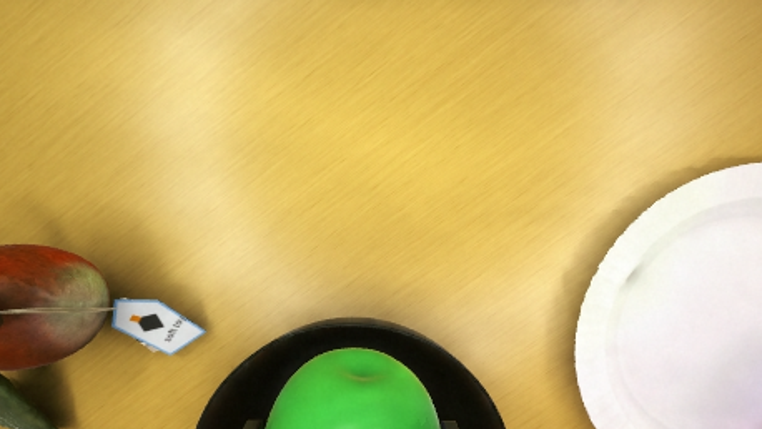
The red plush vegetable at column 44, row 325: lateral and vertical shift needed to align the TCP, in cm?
Left by 15.7 cm, then up by 4.2 cm.
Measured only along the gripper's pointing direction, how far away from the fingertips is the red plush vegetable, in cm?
Around 1.8 cm.
